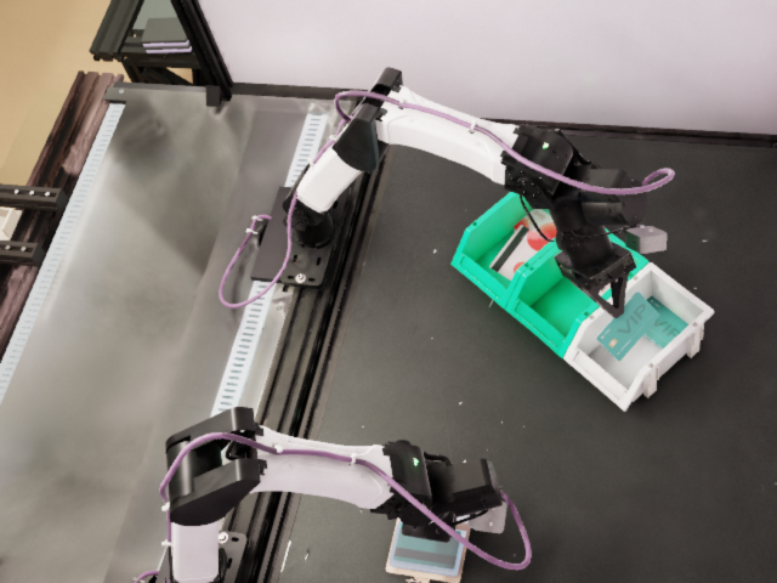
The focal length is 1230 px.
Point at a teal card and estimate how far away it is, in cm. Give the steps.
Pixel: (635, 315)
Opposite edges: (607, 350), (649, 302)
Apparent span = sqrt((649 - 607)^2 + (350 - 302)^2) = 64 px
True span: about 8.6 cm
Distance = focal length * true span / apparent span = 1230 * 8.6 / 64 = 165.3 cm
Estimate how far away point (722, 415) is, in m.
1.71
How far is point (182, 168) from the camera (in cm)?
212.7
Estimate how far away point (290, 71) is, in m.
2.15
